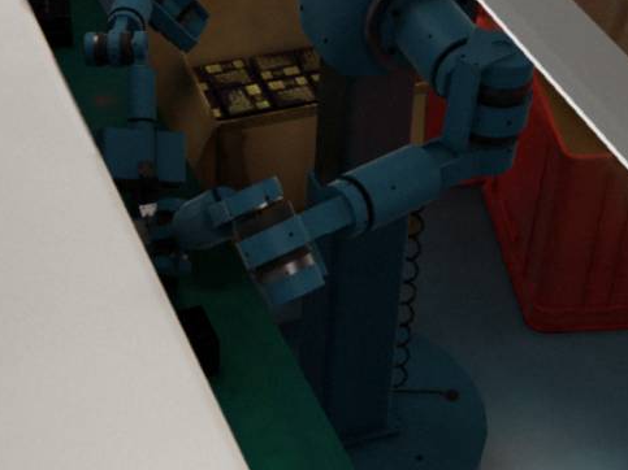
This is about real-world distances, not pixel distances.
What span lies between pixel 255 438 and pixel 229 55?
1221mm

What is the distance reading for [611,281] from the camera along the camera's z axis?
3.56m

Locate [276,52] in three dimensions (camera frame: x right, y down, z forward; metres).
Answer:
(-0.081, -0.394, 3.361)

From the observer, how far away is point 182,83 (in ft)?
9.67

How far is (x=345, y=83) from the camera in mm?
2431

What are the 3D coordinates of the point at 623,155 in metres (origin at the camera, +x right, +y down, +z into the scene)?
(0.213, -0.055, 1.075)

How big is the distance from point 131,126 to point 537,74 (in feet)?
4.29

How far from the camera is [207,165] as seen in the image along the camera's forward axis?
2933 mm

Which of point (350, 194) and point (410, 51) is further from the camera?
point (410, 51)

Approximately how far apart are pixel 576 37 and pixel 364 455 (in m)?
1.85

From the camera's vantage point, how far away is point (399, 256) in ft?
8.82

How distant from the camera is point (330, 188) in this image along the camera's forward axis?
6.488ft

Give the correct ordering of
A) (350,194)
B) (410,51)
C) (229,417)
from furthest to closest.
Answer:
1. (229,417)
2. (410,51)
3. (350,194)

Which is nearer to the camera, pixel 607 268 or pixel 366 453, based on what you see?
pixel 366 453

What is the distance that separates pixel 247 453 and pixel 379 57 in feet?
2.00

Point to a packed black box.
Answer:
(220, 74)

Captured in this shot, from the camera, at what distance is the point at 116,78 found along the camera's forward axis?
303.3cm

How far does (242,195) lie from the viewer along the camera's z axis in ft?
6.20
